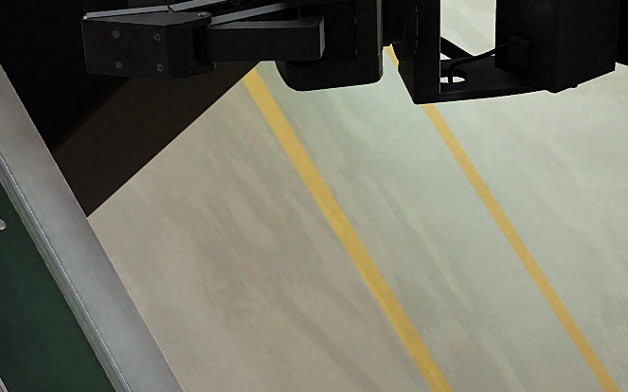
<question>How far into the scene is point (205, 65), counting from the camera in metres? Reply in plain English.</question>
<answer>In camera coordinates, point (205, 65) has a depth of 0.704 meters.</answer>
<question>I'm checking: point (502, 21) further than 0.4 meters from the camera?</question>
<answer>Yes.</answer>
<question>Camera-to-point (561, 57) range in metres? Reply in plain English.</question>
<answer>Point (561, 57) lies at roughly 0.741 meters from the camera.</answer>
<question>Would you say point (588, 67) or point (155, 110) is farther from the camera? Reply in plain English.</question>
<answer>From the camera's viewpoint, the farther of point (588, 67) and point (155, 110) is point (155, 110).</answer>
